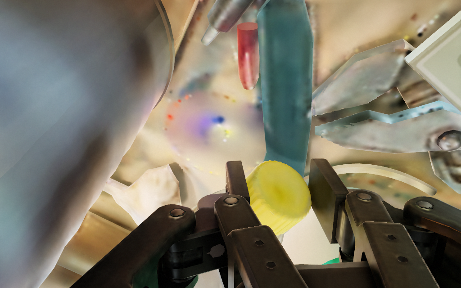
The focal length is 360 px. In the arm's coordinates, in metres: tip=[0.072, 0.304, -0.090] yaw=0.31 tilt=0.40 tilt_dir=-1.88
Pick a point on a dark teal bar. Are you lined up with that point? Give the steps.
Dark teal bar: at (291, 68)
Spot straight below the gripper: (275, 172)
Offset right in the image: about 0.001 m
Offset up in the image: about 0.044 m
Image right, in the arm's axes = (cos(yaw), sin(yaw)) = (cos(0.31), sin(0.31)) = (0.952, 0.305)
Image up, in the arm's axes = (-sin(yaw), cos(yaw)) = (-0.305, 0.952)
Move = offset right * image right + offset up * image up = 0.001 * (0.952, 0.305) + 0.044 * (-0.305, 0.952) = (-0.012, 0.042) m
Goal = tip + move = (0.072, 0.304) + (-0.012, 0.042) = (0.060, 0.346) m
Length of the move = sqrt((-0.012)^2 + 0.042^2) = 0.044 m
Lined up (within 0.02 m)? 0.044 >= 0.02, so no
